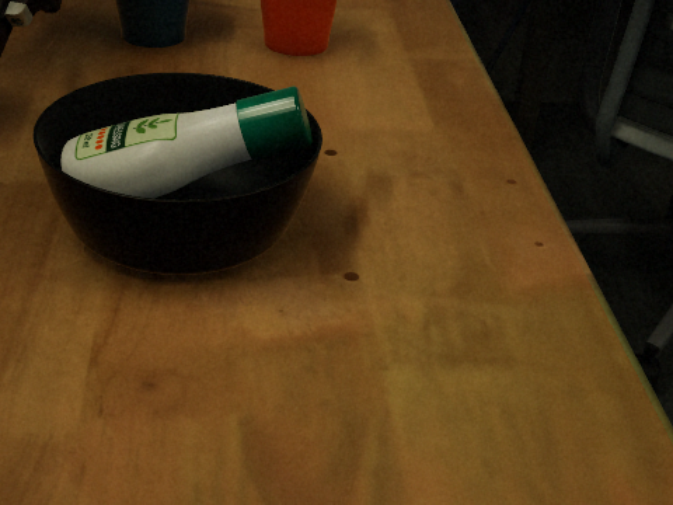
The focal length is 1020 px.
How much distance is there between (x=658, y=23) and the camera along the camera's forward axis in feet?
4.959

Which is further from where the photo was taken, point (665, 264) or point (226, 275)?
point (665, 264)

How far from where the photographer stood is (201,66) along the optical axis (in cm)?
85.8

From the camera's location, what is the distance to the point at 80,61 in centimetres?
84.9

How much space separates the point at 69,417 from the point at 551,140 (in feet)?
7.010

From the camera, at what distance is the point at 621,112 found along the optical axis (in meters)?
1.561

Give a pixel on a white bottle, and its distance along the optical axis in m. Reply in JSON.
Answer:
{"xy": [175, 155], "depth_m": 0.590}

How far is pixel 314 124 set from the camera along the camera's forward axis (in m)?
0.630

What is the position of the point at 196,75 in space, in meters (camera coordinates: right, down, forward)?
(-0.093, -0.118, 0.678)

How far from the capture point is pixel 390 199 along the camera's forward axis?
0.693m

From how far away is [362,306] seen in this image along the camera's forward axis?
1.923 feet

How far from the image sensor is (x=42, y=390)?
50.5 cm

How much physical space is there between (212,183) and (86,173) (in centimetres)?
10.8

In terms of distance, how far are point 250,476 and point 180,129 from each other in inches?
8.75

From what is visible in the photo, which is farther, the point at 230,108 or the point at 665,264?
the point at 665,264

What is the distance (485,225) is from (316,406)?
0.218 meters

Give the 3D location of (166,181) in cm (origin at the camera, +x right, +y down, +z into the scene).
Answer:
(-10.0, -4.1, 59.5)

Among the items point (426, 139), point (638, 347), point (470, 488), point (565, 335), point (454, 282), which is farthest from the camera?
point (638, 347)
